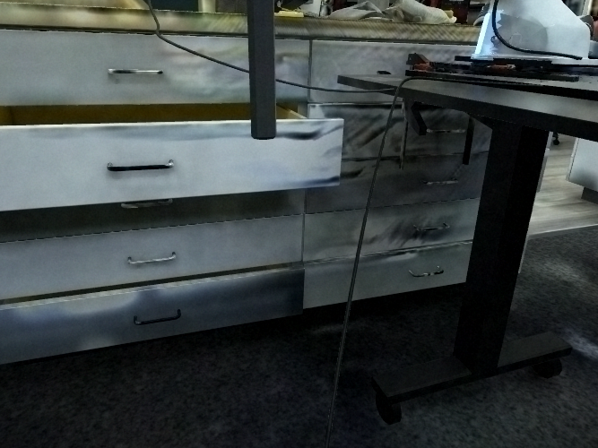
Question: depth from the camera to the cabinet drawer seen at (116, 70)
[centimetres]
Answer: around 81.1 cm

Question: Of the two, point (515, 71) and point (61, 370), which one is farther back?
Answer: point (61, 370)

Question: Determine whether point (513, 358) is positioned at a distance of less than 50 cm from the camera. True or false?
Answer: false

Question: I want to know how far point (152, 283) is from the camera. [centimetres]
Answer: around 125.8 cm

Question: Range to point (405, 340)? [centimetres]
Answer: around 127.5 cm

